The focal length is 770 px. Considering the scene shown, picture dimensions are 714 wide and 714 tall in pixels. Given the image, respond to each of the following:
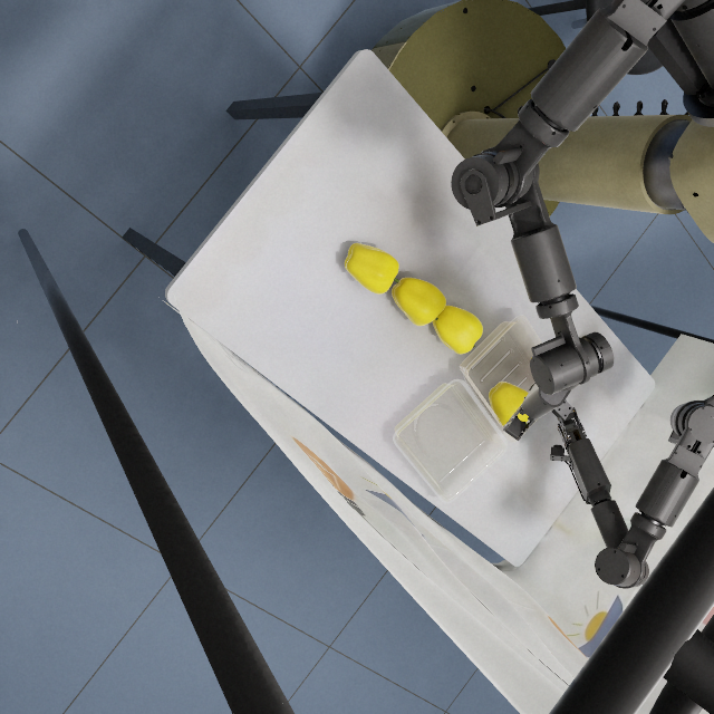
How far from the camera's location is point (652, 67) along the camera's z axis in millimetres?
1807

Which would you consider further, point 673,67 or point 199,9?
point 199,9

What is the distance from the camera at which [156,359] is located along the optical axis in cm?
194.3

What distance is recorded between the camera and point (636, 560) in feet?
4.178

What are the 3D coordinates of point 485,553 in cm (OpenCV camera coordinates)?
(43.3, 66.2, 260.2)

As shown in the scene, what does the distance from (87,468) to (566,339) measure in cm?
132.8

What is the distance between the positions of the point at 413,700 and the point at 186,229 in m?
1.759

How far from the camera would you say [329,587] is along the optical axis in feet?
7.732

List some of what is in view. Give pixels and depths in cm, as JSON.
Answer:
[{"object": "clear plastic box", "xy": [460, 436], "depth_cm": 146.9}, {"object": "yellow pepper", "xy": [420, 293], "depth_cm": 128.9}]

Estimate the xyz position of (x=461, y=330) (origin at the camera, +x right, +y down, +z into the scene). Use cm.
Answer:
(18.0, -4.5, 133.8)

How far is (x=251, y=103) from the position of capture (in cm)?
172.2

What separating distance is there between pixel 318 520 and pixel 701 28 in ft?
5.603

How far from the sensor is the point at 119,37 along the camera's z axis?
5.641 feet

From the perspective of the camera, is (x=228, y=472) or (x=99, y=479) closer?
(x=99, y=479)

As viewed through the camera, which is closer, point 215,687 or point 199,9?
point 199,9

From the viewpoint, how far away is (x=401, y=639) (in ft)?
8.322

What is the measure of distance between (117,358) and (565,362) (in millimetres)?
1212

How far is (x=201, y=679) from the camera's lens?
2243 mm
